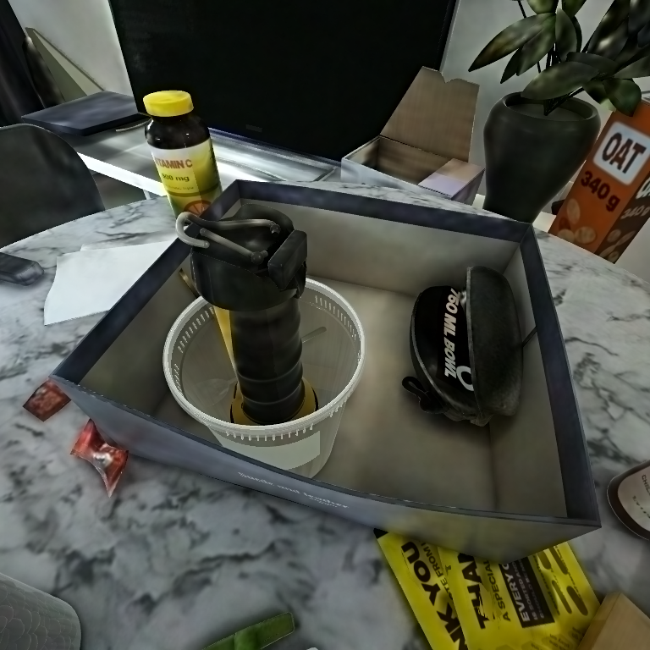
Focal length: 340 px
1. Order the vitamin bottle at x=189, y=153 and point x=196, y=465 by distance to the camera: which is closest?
point x=196, y=465
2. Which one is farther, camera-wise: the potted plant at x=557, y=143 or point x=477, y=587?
potted plant at x=557, y=143
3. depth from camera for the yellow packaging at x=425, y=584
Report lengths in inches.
9.2
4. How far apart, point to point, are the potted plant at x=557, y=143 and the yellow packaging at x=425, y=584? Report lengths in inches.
24.9
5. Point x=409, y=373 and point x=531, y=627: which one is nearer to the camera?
point x=531, y=627
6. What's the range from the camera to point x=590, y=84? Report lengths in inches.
19.4
